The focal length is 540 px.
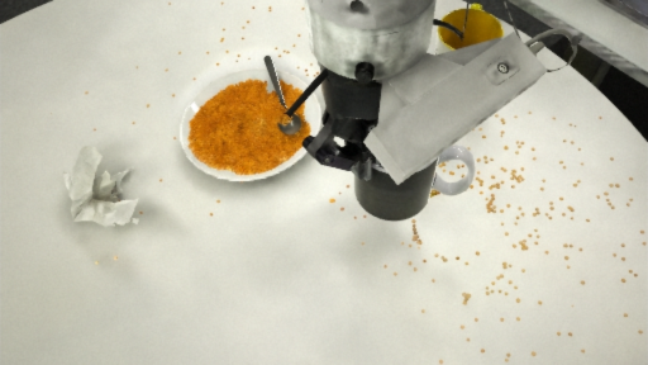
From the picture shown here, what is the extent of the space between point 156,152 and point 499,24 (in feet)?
1.565

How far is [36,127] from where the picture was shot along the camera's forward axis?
0.768 metres

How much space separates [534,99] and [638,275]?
0.264 metres

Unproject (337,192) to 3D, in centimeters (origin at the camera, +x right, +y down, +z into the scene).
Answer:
(1.7, 1.2, 68.5)

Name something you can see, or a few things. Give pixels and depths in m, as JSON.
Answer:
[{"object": "white plate", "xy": [230, 79], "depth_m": 0.772}, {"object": "teaspoon", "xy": [268, 61], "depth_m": 0.776}, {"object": "crumpled white trash", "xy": [105, 200], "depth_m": 0.684}]

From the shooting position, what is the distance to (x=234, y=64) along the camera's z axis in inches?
31.88

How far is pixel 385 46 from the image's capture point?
340mm

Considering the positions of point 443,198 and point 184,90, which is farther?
point 184,90

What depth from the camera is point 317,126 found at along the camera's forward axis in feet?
2.350

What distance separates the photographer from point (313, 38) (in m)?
0.364

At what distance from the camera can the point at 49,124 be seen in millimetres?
769

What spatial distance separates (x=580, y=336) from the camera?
1.892 ft

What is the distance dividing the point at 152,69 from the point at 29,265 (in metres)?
0.327

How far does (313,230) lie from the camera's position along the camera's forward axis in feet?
2.164

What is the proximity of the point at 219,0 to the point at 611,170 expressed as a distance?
2.078 feet

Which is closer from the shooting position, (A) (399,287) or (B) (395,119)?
(B) (395,119)

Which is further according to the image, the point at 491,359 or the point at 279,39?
the point at 279,39

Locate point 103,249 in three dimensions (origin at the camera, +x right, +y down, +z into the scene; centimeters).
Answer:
(-26.9, 8.1, 66.2)
